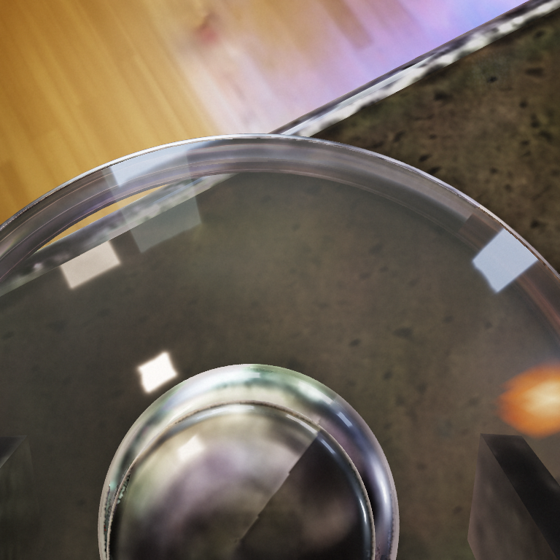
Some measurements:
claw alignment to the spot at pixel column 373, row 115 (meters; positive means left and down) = -0.033, -0.059
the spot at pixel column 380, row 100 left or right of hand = right
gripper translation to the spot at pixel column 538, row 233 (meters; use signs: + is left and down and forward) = -0.078, -0.027, 0.069
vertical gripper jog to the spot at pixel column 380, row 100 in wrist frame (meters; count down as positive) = -0.063
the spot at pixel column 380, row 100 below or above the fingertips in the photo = above
